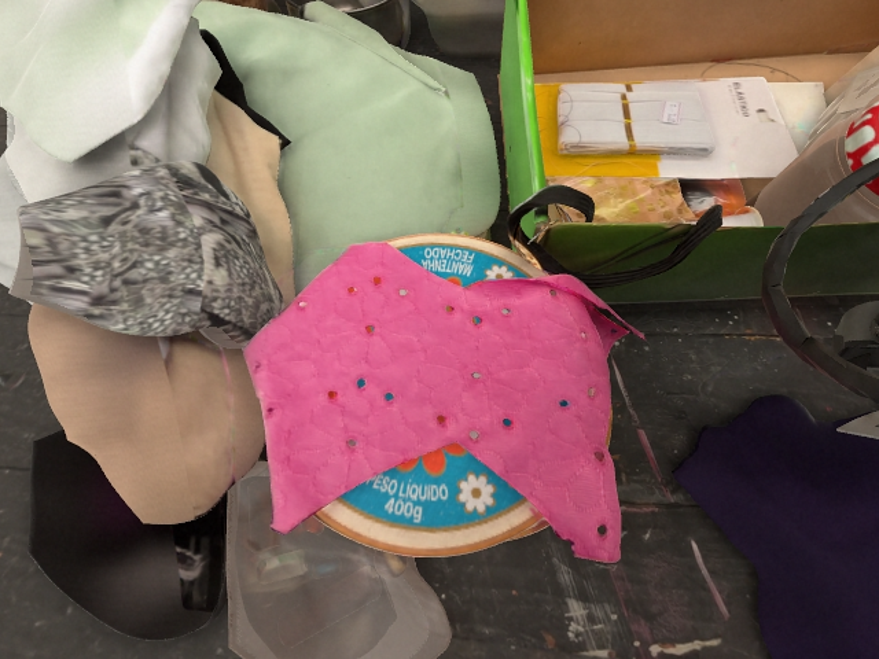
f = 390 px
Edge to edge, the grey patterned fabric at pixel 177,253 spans 0.080 m.
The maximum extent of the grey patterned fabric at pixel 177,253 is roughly 0.114 m.
